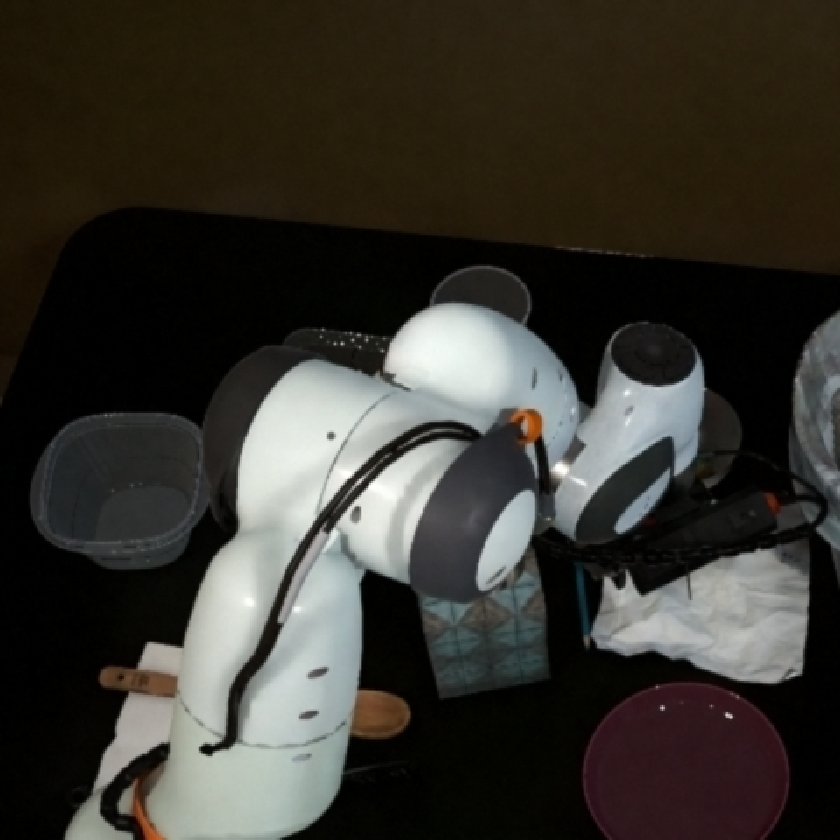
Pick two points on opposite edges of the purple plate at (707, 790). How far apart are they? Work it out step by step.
Physical size ≈ 18.5 cm
Opposite edges: (584, 761), (787, 761)
Size in the image = 787 − 584 = 203 px
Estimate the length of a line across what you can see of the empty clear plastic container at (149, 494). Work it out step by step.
Physical size ≈ 15.4 cm
Opposite edges: (119, 413), (119, 568)
Size in the image = 568 − 413 = 155 px
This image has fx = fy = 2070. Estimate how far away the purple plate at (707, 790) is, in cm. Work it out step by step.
Distance = focal length × physical size / size in the image = 2070 × 18.5 / 203 = 188.6 cm
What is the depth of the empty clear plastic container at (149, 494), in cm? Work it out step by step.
Distance = focal length × physical size / size in the image = 2070 × 15.4 / 155 = 205.7 cm
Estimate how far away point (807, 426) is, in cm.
179.7
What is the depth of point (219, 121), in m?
2.205
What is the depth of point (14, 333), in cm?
258.8
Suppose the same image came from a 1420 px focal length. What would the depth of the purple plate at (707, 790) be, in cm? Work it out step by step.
Distance = focal length × physical size / size in the image = 1420 × 18.5 / 203 = 129.4 cm
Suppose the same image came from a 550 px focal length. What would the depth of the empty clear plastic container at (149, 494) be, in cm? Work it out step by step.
Distance = focal length × physical size / size in the image = 550 × 15.4 / 155 = 54.6 cm
